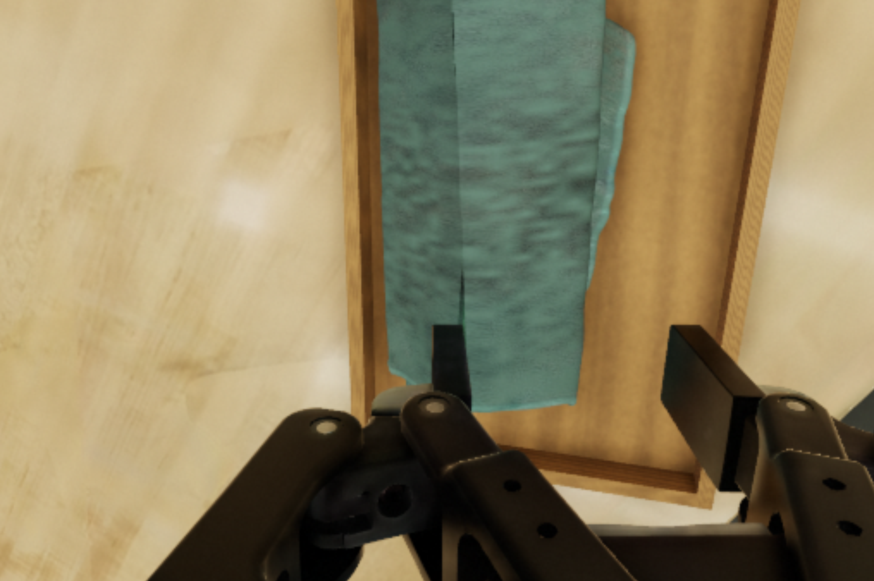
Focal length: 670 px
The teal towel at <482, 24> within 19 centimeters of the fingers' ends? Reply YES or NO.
YES
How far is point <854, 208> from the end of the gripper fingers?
approximately 20.7 centimeters
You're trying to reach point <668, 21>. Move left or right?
right
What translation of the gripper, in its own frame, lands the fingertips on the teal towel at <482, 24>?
1.1 centimeters left, 8.2 centimeters up and 11.1 centimeters forward
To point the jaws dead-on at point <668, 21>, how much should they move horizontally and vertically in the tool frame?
7.1 centimeters right and 8.4 centimeters up
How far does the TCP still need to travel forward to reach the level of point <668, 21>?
approximately 14.8 centimeters
